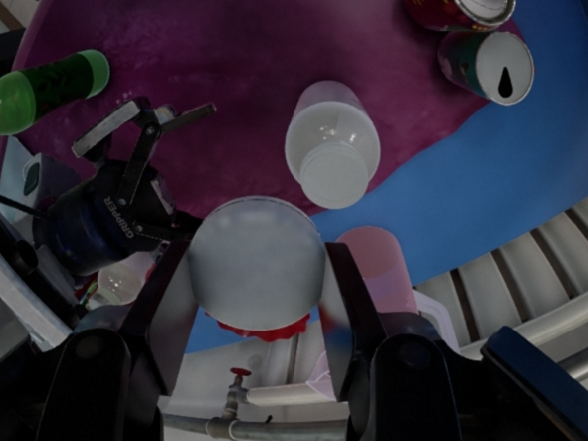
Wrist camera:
Depth of the translucent white bottle near (341, 137) from the viewer?
I'd say 0.164 m.
Depth of the spot at pixel (482, 194) from the viewer?
I'd say 0.328 m.
Depth of the green drink can near (492, 60) from the viewer?
I'd say 0.165 m.
Depth of the green drink bottle near (5, 101) from the viewer?
I'd say 0.141 m.
Depth of the spot at pixel (458, 317) from the viewer?
I'd say 0.368 m.
